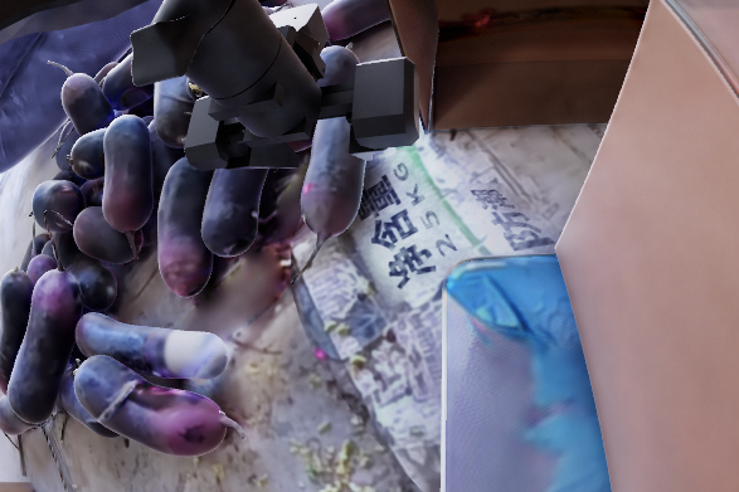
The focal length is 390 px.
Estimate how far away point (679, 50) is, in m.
0.064
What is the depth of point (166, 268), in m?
0.314
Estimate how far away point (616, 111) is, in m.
0.103
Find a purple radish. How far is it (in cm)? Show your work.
Position in the image: (334, 175)
Endpoints: (301, 196), (358, 208)
Apparent span = √((358 - 301)² + (208 - 196)²) = 58 px
Actual span ≈ 5.1 cm
Depth = focal length × actual span / apparent span = 390 × 5.1 / 58 = 34.3 cm
